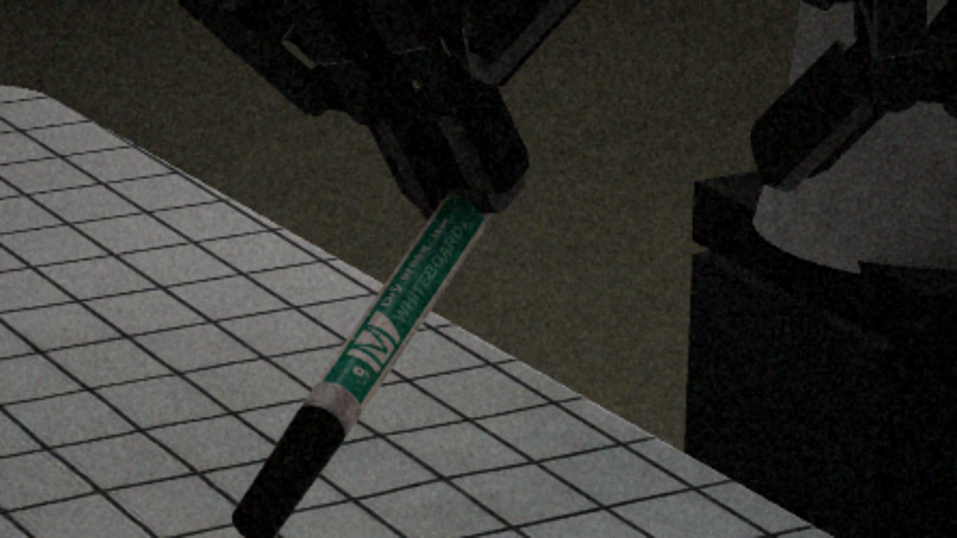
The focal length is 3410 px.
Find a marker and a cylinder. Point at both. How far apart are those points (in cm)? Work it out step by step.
Marker: at (379, 321), depth ≈ 100.8 cm
Cylinder: at (308, 431), depth ≈ 97.8 cm
Gap in the image plane ≈ 3.7 cm
Depth gap = 100.8 - 97.8 = 3.0 cm
Total distance = √(gap in the image plane² + depth gap²) = √(3.7² + 3.0²) = 4.8 cm
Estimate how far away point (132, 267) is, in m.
1.471
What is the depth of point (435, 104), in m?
1.026
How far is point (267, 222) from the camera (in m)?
1.531
